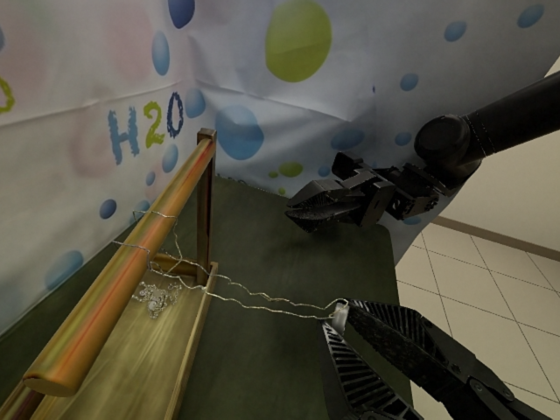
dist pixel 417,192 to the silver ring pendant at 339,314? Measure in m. 0.362 m
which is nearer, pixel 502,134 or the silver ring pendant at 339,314 the silver ring pendant at 339,314
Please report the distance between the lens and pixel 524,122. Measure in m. 0.371 m
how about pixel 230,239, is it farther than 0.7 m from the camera no
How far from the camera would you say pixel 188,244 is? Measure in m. 0.458 m
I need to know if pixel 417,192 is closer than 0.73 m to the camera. yes
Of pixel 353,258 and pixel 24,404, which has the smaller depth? pixel 24,404
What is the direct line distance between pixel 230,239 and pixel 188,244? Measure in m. 0.079 m
